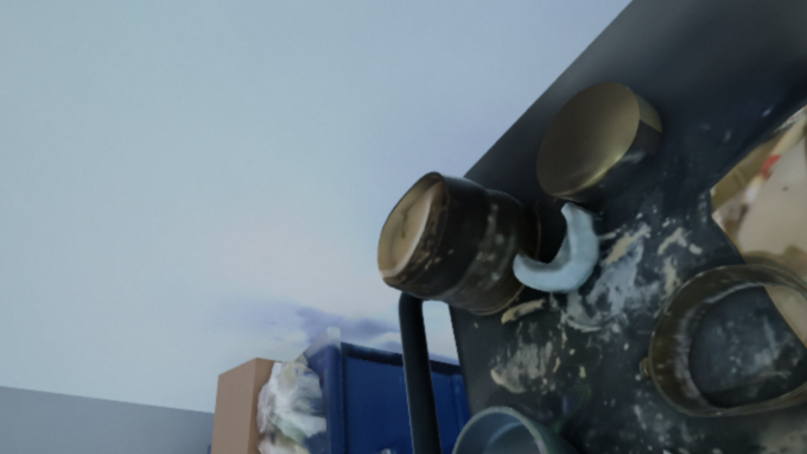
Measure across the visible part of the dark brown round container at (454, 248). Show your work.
Actual span: about 11.5 cm
Edge pixels: (435, 300), (478, 184)
Span in pixels = sqrt((478 - 435)^2 + (300 - 184)^2) = 124 px
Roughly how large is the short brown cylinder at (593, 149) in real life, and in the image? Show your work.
Actual span: about 9.8 cm
Edge pixels: (559, 197), (636, 93)
Span in pixels = sqrt((636 - 559)^2 + (197 - 93)^2) = 129 px
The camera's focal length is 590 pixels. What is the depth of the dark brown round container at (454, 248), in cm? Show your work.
Depth = focal length * actual span / span in pixels = 590 * 11.5 / 124 = 54.7 cm
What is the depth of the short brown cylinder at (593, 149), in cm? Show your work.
Depth = focal length * actual span / span in pixels = 590 * 9.8 / 129 = 44.8 cm
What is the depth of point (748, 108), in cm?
40.5
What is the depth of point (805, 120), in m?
0.369
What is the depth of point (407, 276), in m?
0.574
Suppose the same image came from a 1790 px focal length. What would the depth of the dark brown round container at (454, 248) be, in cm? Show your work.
Depth = focal length * actual span / span in pixels = 1790 * 11.5 / 124 = 166.0 cm
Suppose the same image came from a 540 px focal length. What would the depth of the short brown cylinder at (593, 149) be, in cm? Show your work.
Depth = focal length * actual span / span in pixels = 540 * 9.8 / 129 = 41.0 cm
